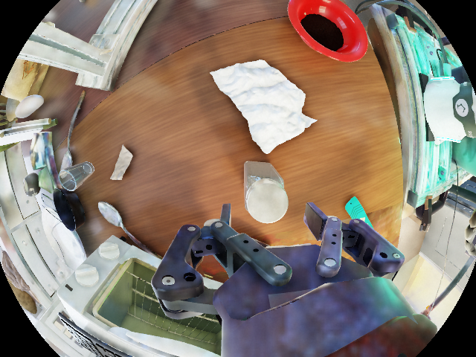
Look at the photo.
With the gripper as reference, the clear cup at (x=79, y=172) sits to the left.
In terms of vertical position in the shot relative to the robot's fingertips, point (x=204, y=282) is further down.
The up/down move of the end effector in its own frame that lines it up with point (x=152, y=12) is 32.8cm up.
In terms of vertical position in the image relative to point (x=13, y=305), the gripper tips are further up.
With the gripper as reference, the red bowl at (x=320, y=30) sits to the right.
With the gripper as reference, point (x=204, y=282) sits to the left.
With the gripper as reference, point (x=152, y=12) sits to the left.
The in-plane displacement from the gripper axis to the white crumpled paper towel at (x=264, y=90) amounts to 0.9cm right and 13.6cm up.
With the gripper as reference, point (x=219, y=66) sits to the left.
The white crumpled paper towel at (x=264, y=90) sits 16.5cm from the gripper's fingertips.
